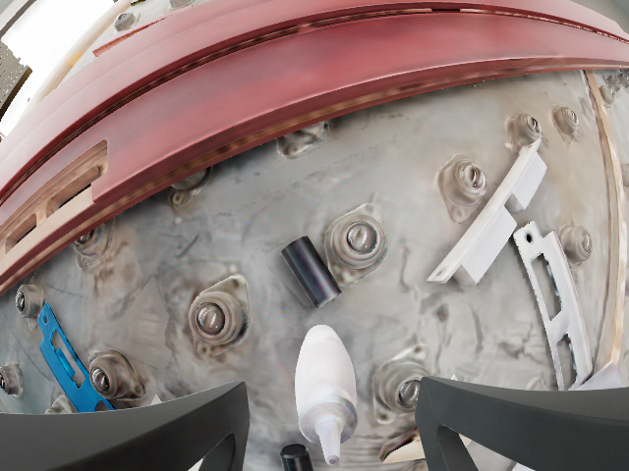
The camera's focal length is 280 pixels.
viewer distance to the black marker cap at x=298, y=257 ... 0.123 metres
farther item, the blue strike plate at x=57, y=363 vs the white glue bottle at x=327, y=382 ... the blue strike plate
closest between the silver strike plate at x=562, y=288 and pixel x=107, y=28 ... the silver strike plate at x=562, y=288
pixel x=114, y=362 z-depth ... 0.116 metres
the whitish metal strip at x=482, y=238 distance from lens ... 0.122 metres
